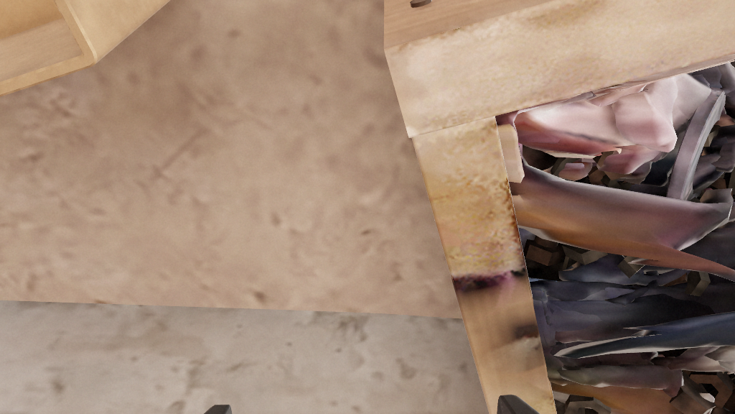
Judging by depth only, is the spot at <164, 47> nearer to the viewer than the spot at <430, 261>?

yes

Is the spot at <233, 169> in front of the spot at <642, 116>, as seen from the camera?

no

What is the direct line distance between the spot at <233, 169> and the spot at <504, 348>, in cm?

about 22.9 centimetres

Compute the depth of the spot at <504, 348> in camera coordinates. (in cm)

about 20.2 centimetres

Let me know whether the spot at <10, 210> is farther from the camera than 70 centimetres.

no

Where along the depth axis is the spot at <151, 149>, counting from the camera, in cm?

about 37.8 centimetres

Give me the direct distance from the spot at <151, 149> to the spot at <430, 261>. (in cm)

about 18.5 centimetres

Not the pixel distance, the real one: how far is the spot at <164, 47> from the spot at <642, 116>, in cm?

about 26.7 centimetres

